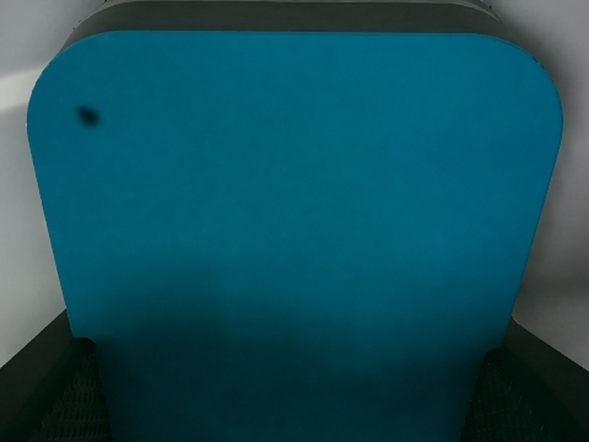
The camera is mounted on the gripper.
(1) Need depth of point [557, 422] from the camera.
Solution: Its depth is about 0.057 m.
(2) How far away does point [81, 373] sit from the point where this was shot?
Solution: That's 0.064 m.
(3) Give me the range from the camera to point [228, 319].
Solution: It's 0.067 m away.
(4) Can you tell how far point [66, 364] is from the camera?
Solution: The depth is 0.063 m.
